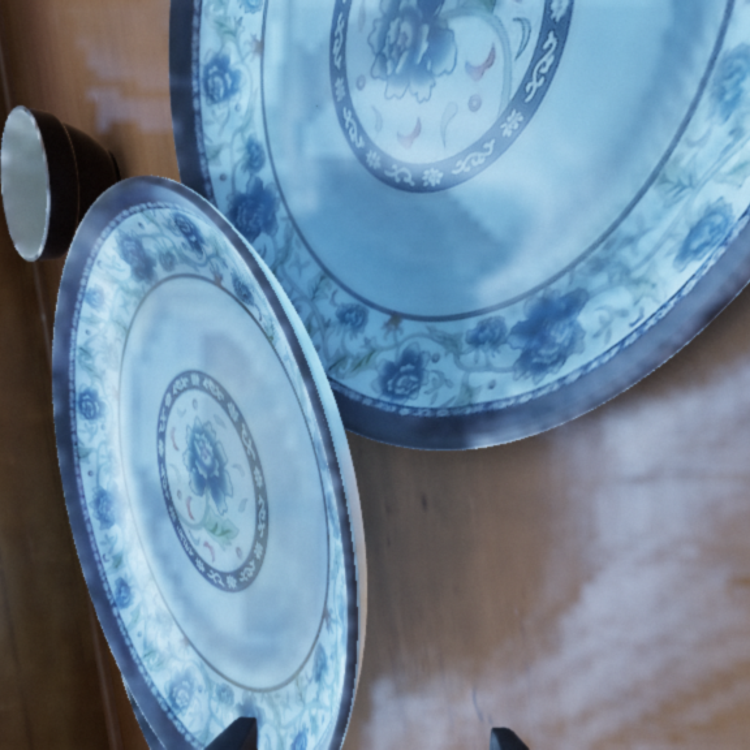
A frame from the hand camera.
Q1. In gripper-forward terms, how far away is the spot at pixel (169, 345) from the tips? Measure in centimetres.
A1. 11.7 cm ahead.

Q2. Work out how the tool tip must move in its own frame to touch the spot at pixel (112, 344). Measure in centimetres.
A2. Move the gripper 9.7 cm left, 4.0 cm up and 14.2 cm forward.

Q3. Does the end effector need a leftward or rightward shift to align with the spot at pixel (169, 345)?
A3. Pretty sure it's left.

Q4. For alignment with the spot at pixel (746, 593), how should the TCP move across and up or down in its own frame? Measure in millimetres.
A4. Go 64 mm right and 20 mm up.

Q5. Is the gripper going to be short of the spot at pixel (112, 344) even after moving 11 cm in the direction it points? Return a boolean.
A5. True

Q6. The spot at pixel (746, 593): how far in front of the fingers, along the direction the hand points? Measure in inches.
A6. Something like 0.6 in.

